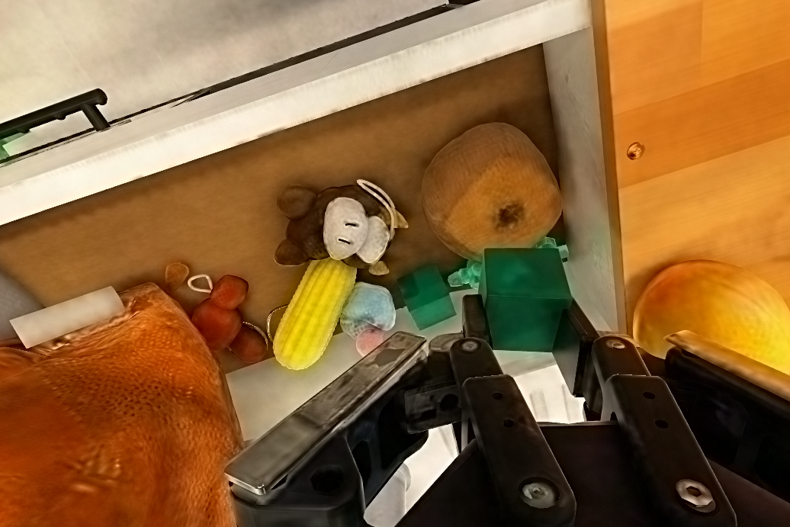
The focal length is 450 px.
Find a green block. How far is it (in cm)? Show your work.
Pixel: (518, 319)
Endpoints: (525, 248), (525, 351)
Apparent size = 351 − 248 = 103 px
Real size ≈ 3.9 cm
Distance from the camera = focal length × real size / apparent size = 450 × 3.9 / 103 = 17.0 cm
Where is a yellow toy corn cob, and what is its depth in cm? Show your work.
Pixel: (311, 310)
Endpoints: (289, 303), (336, 324)
Apparent size = √((336 − 289)² + (324 − 303)²) = 51 px
Real size ≈ 3.2 cm
Distance from the camera = focal length × real size / apparent size = 450 × 3.2 / 51 = 28.2 cm
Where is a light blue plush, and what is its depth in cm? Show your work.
Pixel: (374, 304)
Endpoints: (354, 340), (383, 287)
Apparent size = √((383 − 354)² + (340 − 287)²) = 60 px
Real size ≈ 3.8 cm
Distance from the camera = focal length × real size / apparent size = 450 × 3.8 / 60 = 28.5 cm
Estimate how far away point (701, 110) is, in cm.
17.2
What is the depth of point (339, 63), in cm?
19.3
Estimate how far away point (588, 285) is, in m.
0.286
